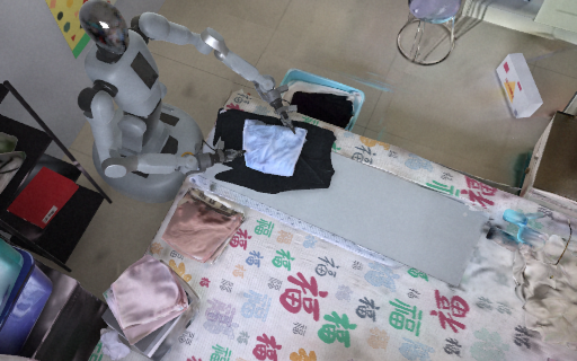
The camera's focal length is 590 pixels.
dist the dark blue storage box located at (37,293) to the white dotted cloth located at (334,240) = 1.3 m.
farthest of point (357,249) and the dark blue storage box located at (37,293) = Point (357,249).
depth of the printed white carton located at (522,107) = 3.4 m.
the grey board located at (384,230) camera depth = 2.8 m.
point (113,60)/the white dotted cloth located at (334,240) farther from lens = The white dotted cloth located at (334,240).
